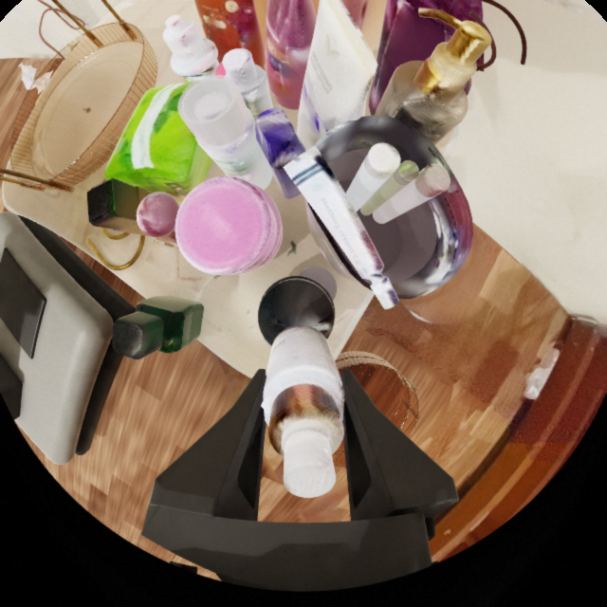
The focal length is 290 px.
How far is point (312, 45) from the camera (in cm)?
12.3
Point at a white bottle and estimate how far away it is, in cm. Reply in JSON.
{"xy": [306, 360], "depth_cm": 12.6}
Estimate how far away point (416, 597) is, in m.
0.010
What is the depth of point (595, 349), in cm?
42.8
